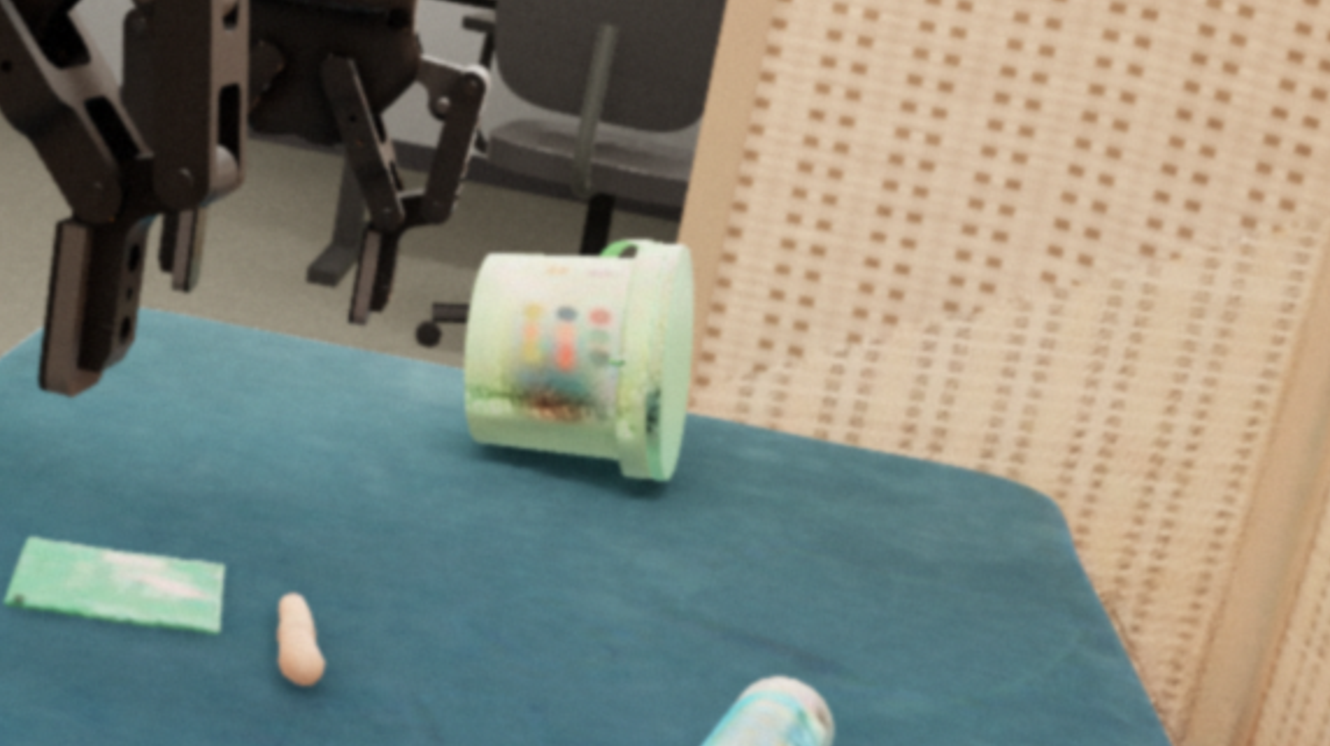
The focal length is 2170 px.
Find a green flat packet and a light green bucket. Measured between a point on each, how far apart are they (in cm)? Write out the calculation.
Green flat packet: pixel (75, 584), depth: about 102.5 cm
Light green bucket: pixel (524, 366), depth: about 131.5 cm
Gap in the image plane: about 23.4 cm
Depth gap = 131.5 - 102.5 = 29.0 cm
Distance = sqrt(gap in the image plane^2 + depth gap^2) = sqrt(23.4^2 + 29.0^2) = 37.3 cm
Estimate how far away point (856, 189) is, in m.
1.558
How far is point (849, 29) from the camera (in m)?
1.531
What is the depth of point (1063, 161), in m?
1.528
